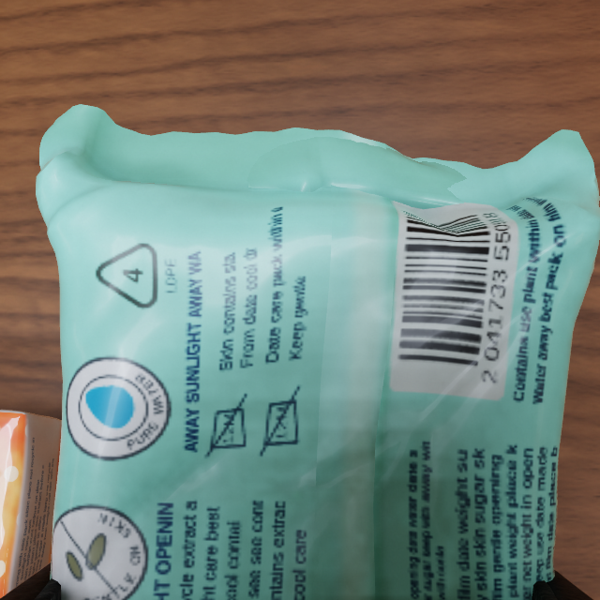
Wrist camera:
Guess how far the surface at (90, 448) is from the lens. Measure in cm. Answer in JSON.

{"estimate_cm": 8.2}

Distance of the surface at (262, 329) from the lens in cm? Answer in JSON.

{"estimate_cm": 8.8}

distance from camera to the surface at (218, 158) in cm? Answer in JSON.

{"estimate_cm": 10.2}

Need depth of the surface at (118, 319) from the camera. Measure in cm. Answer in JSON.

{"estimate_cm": 8.5}

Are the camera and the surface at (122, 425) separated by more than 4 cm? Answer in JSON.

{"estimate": true}

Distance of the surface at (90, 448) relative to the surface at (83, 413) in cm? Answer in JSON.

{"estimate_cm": 0.4}

